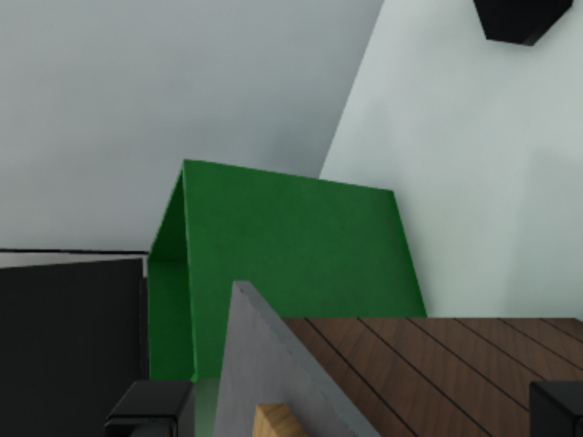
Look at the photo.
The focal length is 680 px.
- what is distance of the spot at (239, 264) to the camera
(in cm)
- 30.0 cm
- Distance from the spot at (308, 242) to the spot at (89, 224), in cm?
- 17.6 cm
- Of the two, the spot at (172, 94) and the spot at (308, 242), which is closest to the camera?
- the spot at (308, 242)
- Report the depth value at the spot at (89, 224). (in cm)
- 43.3 cm
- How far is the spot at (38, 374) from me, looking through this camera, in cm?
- 36.1 cm
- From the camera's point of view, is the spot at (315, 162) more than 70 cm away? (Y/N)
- N
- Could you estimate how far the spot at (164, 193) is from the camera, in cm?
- 43.2 cm
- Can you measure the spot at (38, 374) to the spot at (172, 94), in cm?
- 16.6 cm
